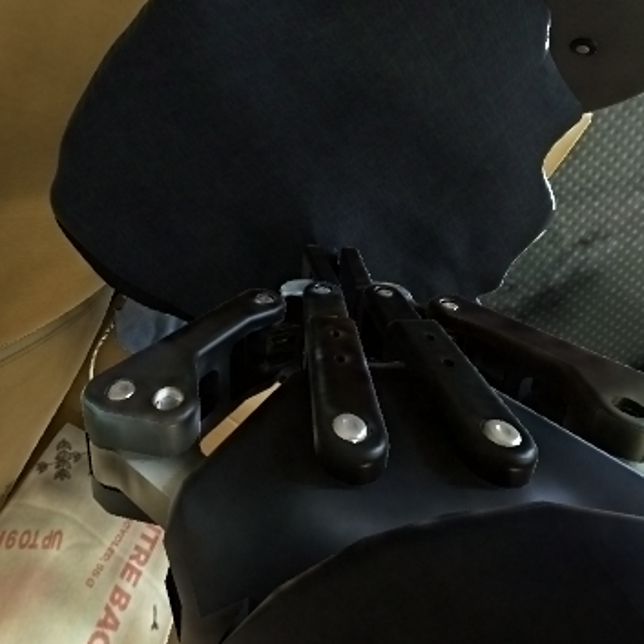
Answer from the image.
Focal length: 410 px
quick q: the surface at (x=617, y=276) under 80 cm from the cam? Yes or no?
No
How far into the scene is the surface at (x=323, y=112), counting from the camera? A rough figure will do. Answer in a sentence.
In this image, the depth of the surface at (x=323, y=112) is roughly 16 cm.
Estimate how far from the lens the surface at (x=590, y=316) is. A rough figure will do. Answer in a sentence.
The distance from the camera to the surface at (x=590, y=316) is 137 cm.
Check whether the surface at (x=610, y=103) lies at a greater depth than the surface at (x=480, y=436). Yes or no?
Yes
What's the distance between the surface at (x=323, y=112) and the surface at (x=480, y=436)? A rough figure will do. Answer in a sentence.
From the surface at (x=323, y=112) to the surface at (x=480, y=436) it is 14 cm.
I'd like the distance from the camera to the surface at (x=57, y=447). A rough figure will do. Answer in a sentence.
In camera coordinates, the surface at (x=57, y=447) has a depth of 68 cm.
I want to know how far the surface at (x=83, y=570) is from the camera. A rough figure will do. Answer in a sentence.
Looking through the camera, the surface at (x=83, y=570) is about 61 cm away.
